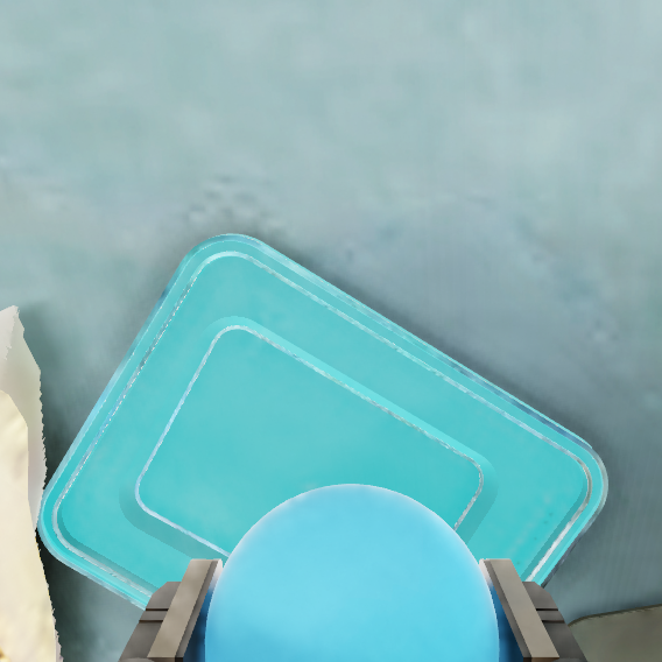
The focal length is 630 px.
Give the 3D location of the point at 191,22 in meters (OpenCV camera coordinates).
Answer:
(-0.040, -0.089, 0.183)

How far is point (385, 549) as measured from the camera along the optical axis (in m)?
0.121

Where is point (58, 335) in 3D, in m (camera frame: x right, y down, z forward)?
(-0.084, 0.001, 0.198)

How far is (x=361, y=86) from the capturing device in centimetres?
18.5

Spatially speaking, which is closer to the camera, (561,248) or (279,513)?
(279,513)

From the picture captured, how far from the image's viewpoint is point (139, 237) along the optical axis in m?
0.193

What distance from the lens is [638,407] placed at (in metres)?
0.198

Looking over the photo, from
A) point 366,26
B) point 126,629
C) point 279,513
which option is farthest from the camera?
point 126,629

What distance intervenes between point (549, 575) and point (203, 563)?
0.360ft

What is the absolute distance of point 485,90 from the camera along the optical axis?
0.184 metres

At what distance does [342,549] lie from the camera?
12.0cm

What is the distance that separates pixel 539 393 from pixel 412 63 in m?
0.107

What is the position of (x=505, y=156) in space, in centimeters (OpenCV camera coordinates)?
(5.2, -5.2, 18.7)

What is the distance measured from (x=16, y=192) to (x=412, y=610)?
161mm

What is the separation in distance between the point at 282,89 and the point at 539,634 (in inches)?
6.06

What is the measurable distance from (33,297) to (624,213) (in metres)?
0.181

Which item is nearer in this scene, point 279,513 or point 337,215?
point 279,513

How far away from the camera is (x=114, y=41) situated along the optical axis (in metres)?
0.184

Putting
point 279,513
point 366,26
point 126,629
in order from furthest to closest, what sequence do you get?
point 126,629 > point 366,26 > point 279,513

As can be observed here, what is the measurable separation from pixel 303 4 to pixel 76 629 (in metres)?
0.210

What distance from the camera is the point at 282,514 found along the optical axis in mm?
134

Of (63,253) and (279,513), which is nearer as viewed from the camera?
(279,513)

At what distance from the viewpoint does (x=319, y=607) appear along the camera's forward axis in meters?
0.114
